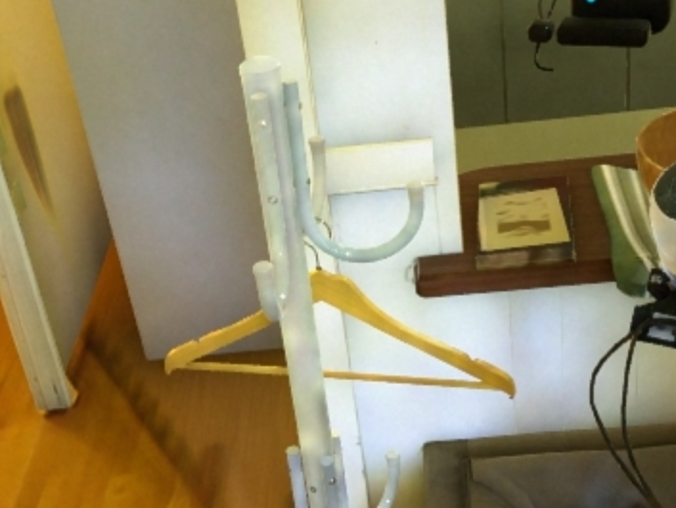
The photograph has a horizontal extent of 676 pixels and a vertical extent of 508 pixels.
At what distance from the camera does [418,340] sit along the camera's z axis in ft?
4.396

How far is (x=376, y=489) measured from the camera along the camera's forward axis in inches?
81.18

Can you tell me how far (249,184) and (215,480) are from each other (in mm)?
791

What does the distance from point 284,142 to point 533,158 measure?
1.317 meters

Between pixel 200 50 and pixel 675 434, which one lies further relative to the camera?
pixel 200 50

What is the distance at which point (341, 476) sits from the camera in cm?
140.2

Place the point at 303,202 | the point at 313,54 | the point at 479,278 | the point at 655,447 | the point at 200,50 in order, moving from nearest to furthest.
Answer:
the point at 303,202, the point at 313,54, the point at 479,278, the point at 655,447, the point at 200,50

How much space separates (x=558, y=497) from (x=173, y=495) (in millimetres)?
1381

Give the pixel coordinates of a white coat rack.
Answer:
(303, 355)

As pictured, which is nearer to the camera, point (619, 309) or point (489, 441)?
point (619, 309)

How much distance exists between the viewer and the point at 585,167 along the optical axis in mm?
1996

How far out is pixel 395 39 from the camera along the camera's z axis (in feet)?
5.334

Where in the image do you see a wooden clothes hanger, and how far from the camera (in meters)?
(349, 298), 1.336 meters

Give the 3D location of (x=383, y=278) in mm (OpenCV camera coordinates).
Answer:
(73, 39, 1831)

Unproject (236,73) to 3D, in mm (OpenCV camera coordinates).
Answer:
(-260, -462, 2997)

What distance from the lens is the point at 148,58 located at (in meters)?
2.979

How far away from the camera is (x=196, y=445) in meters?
3.139

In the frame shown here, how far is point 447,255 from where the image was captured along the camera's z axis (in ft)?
5.909

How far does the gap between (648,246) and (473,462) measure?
47.3 centimetres
